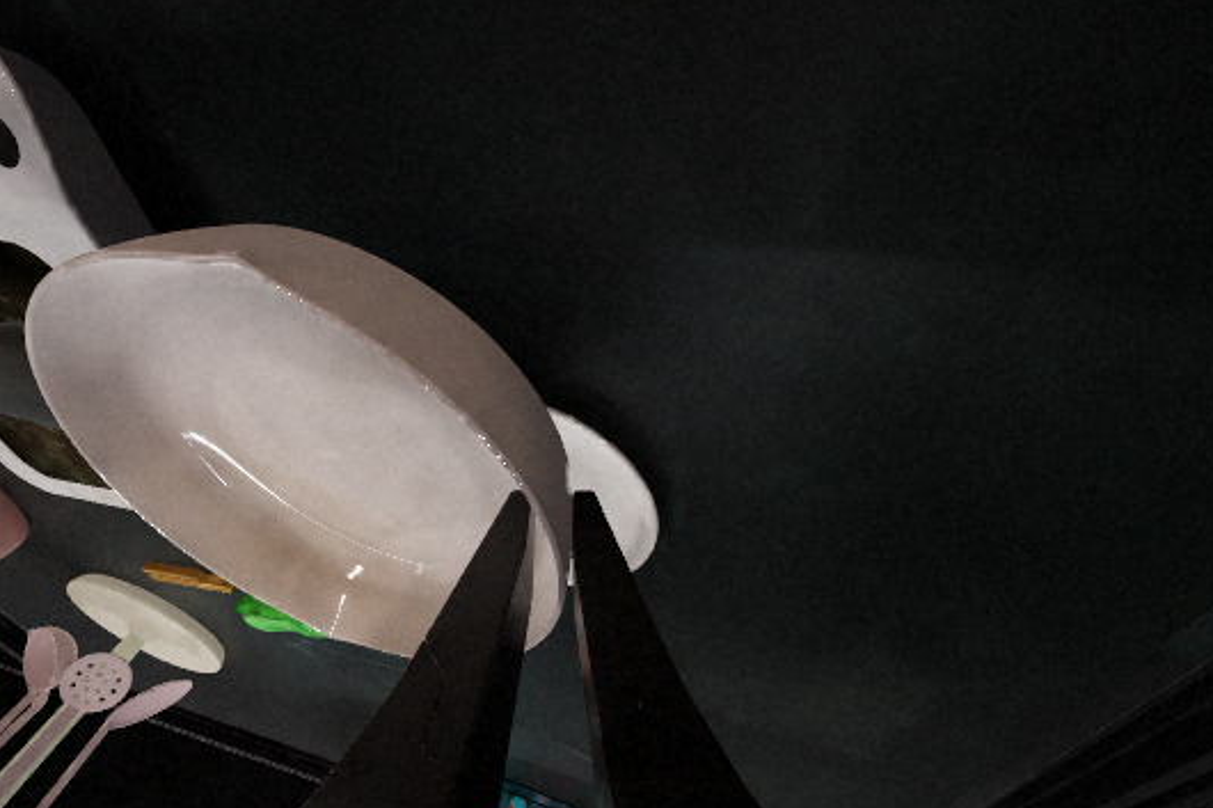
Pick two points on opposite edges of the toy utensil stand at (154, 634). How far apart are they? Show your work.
Actual size ≈ 13.0 cm
Edges: (66, 590), (221, 668)
Apparent size = √((221 - 66)² + (668 - 590)²) = 174 px
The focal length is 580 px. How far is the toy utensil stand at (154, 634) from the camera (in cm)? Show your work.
Depth = focal length · actual size / apparent size = 580 · 13.0 / 174 = 43.3 cm
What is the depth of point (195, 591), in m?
0.396
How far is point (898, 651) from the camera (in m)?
0.220
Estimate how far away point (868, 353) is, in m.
0.145
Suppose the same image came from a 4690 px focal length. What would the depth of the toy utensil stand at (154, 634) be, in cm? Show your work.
Depth = focal length · actual size / apparent size = 4690 · 13.0 / 174 = 350.4 cm
